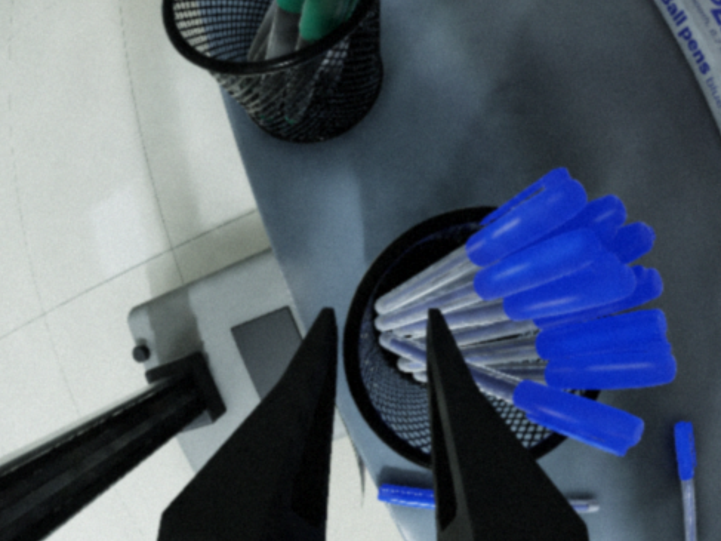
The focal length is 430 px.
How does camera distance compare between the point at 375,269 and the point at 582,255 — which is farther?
the point at 375,269

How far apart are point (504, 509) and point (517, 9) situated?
262 mm

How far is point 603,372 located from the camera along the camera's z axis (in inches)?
4.21

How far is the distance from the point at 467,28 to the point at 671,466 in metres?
0.313

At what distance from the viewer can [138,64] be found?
45.39 inches

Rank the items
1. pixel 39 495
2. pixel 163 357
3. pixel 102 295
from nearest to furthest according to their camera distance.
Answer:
pixel 39 495
pixel 163 357
pixel 102 295

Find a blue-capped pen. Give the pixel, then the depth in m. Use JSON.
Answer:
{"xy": [446, 297], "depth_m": 0.147}

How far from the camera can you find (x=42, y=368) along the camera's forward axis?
1.200m

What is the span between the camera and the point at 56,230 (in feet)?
3.882

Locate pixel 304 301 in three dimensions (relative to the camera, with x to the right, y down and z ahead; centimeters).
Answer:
(-3.0, 1.7, 22.6)

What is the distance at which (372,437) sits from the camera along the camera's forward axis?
0.225 metres

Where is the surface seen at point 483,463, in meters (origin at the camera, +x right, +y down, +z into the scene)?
(0.022, 0.035, 0.070)

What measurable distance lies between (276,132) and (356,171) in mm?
48

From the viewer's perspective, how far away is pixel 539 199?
0.096m

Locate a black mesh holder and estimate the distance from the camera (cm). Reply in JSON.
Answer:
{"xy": [336, 129], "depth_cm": 21.5}

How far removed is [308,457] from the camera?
0.110 m

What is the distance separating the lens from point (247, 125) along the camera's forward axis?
8.93 inches

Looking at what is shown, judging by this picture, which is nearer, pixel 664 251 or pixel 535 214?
pixel 535 214

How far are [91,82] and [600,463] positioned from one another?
5.340 ft
